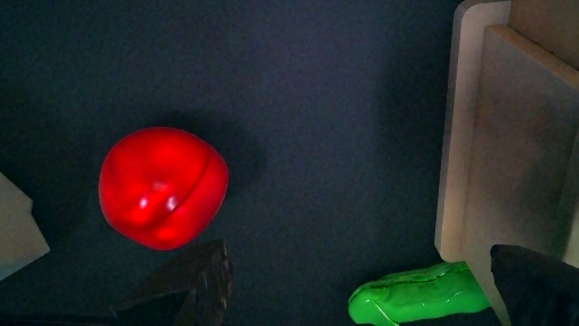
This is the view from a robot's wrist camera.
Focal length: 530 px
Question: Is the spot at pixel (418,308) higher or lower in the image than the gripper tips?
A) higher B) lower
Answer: B

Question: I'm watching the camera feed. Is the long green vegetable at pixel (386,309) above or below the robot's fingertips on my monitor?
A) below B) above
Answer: A

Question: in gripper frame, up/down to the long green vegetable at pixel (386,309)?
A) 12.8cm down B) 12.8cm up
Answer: A

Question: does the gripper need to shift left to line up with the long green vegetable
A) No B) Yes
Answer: A

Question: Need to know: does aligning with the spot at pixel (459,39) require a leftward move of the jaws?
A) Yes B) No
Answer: B

